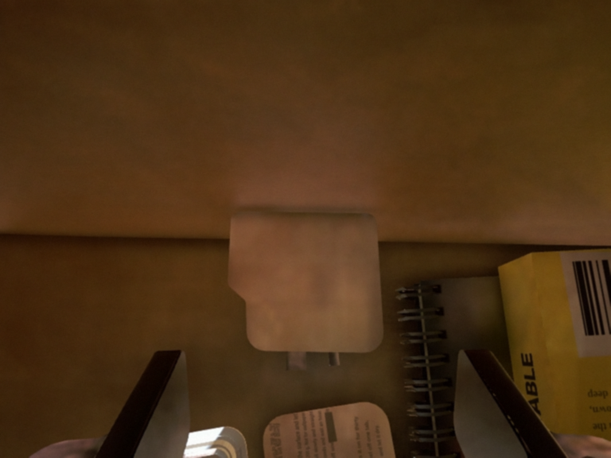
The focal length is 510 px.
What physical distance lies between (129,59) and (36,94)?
25 mm

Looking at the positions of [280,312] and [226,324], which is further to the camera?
[226,324]

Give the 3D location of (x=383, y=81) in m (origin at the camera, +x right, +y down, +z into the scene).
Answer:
(0.014, -0.027, 0.092)

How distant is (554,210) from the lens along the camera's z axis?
0.164 m

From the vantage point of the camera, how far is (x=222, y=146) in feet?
0.394

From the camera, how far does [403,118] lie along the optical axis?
10.5 cm

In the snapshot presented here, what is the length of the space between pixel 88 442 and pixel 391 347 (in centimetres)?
13.4

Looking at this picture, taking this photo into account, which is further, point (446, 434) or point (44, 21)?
point (446, 434)

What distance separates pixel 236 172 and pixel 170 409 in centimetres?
6.3

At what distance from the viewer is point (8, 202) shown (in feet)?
0.545

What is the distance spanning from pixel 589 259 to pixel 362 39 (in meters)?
0.126

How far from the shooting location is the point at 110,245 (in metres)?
0.208

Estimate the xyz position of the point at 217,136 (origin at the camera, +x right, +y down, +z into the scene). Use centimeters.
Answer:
(-2.0, -2.1, 11.5)

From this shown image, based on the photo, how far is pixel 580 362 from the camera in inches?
6.25

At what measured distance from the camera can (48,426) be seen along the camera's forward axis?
7.57 inches

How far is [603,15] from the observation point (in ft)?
0.243
